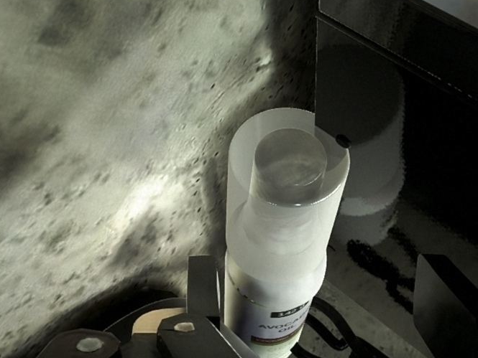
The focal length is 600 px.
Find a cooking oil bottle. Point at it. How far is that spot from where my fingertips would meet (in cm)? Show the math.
Where the fingertips would meet: at (310, 283), depth ~ 17.1 cm
Cooking oil bottle: at (300, 206), depth ~ 23.7 cm
Forward = object depth - fingertip depth = 23.7 - 17.1 = 6.6 cm
Right of the fingertips ~ 0.8 cm
Down from the fingertips ~ -1.7 cm
Distance = sqrt(forward**2 + right**2 + down**2) = sqrt(6.6**2 + 0.8**2 + (-1.7)**2) = 6.9 cm
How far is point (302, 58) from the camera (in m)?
0.272
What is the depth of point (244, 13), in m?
0.209
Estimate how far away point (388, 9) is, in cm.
16.7
